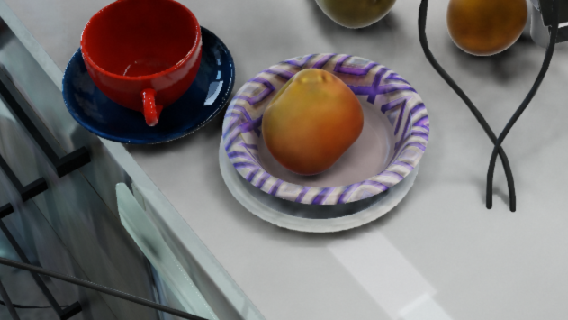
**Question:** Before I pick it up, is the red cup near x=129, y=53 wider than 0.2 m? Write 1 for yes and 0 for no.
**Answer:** 0

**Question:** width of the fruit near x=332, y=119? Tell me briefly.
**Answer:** 0.075 m or so.

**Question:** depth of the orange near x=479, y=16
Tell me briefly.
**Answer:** It's roughly 0.842 m from the lens.

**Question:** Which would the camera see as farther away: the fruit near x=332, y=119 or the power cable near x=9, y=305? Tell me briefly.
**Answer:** The power cable is the more distant one.

